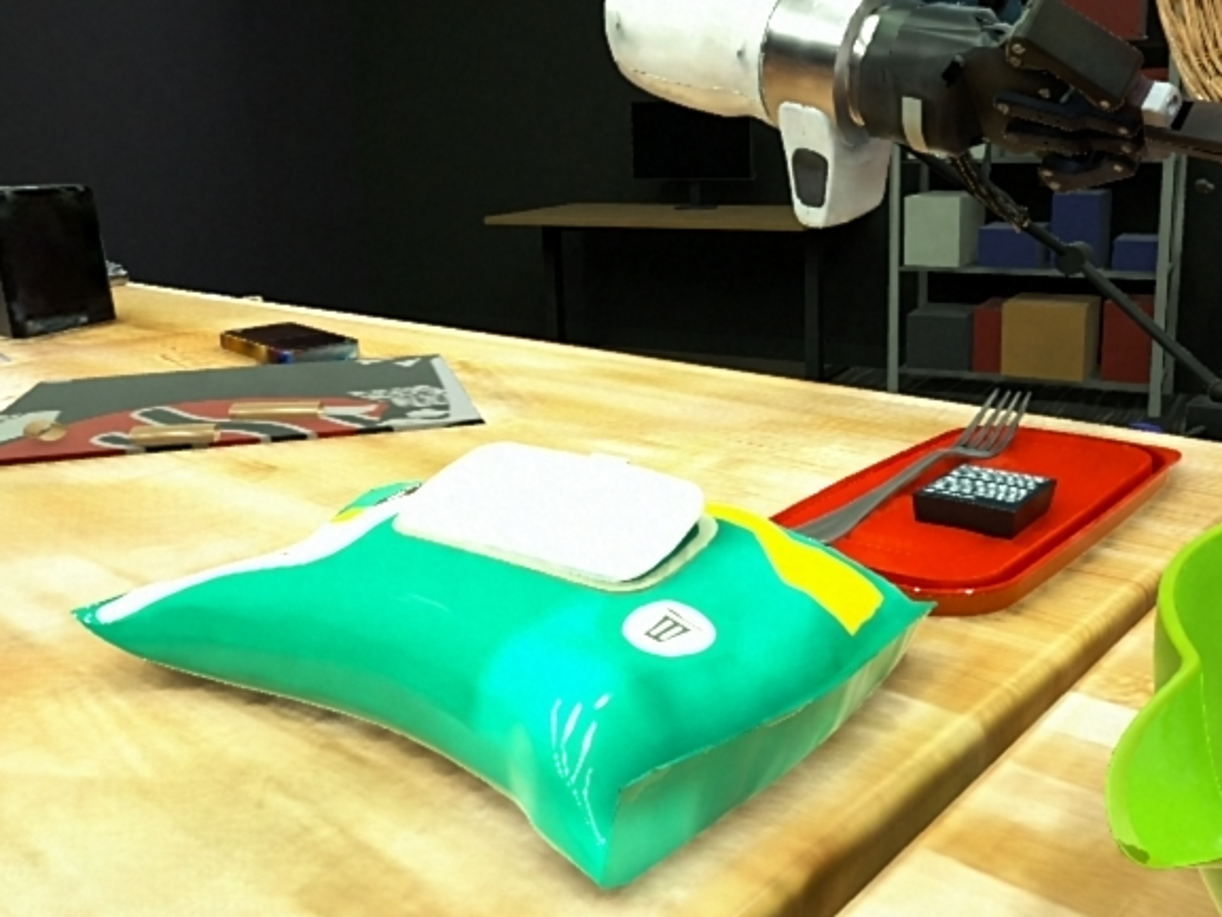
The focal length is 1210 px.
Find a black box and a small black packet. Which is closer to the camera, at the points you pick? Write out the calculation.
Black box: pixel (34, 238), depth ≈ 108.7 cm
Small black packet: pixel (1000, 509), depth ≈ 48.4 cm
Comparison: 48.4 < 108.7
Closer: small black packet
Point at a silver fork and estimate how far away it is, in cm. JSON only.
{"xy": [839, 517], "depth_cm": 51.1}
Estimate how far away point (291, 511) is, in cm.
59.2
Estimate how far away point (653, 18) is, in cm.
67.6
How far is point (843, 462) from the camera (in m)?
0.645
